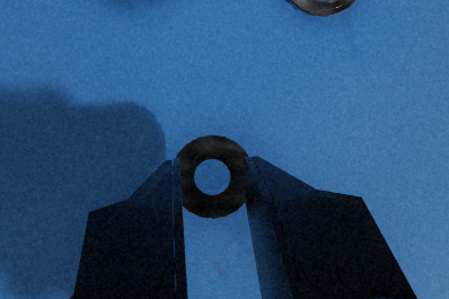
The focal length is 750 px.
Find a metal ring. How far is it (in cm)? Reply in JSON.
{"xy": [213, 150], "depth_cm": 13.2}
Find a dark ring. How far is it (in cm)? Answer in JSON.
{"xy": [329, 6], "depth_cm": 15.9}
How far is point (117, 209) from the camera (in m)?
0.101
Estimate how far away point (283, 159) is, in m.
0.163
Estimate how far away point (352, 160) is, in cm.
16.2
